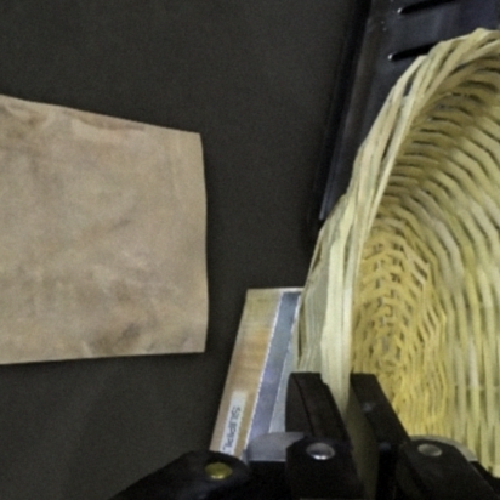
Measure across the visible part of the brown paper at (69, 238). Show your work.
Physical size ~ 12.8 cm
Edges: (67, 108), (71, 359)
Apparent size = sqrt((71 - 67)**2 + (359 - 108)**2) = 251 px
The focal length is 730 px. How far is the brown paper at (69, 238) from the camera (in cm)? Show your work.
Depth = focal length * physical size / apparent size = 730 * 12.8 / 251 = 37.2 cm
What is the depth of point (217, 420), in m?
0.44
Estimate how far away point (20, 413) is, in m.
0.36
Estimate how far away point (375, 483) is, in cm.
13.5
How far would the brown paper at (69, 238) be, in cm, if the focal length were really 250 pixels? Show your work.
Depth = focal length * physical size / apparent size = 250 * 12.8 / 251 = 12.7 cm
